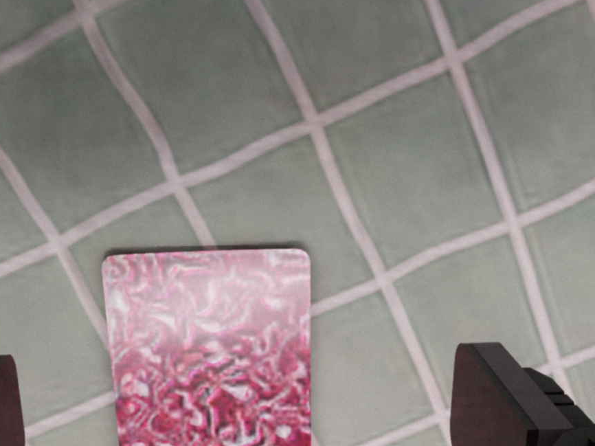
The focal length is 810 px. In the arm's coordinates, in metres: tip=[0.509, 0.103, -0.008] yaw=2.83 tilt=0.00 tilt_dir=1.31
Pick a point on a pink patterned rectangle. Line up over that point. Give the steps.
Pink patterned rectangle: at (165, 313)
Going straight down, the gripper lands at: (234, 277)
Offset right in the image ≈ -0.019 m
Offset up in the image ≈ -0.010 m
Image right, in the arm's axes = (cos(yaw), sin(yaw)) = (cos(2.83), sin(2.83)) = (-0.952, 0.307)
Image up, in the arm's axes = (-sin(yaw), cos(yaw)) = (-0.307, -0.952)
Move = offset right × image right + offset up × image up = -0.019 × (-0.952, 0.307) + (-0.010) × (-0.307, -0.952) = (0.021, 0.004) m
Target = tip + move = (0.509, 0.103) + (0.021, 0.004) = (0.530, 0.107) m
Distance to move = √(0.021² + 0.004²) = 0.021 m
Lined up before the move (within 0.02 m)? 0.021 ≥ 0.02, so no
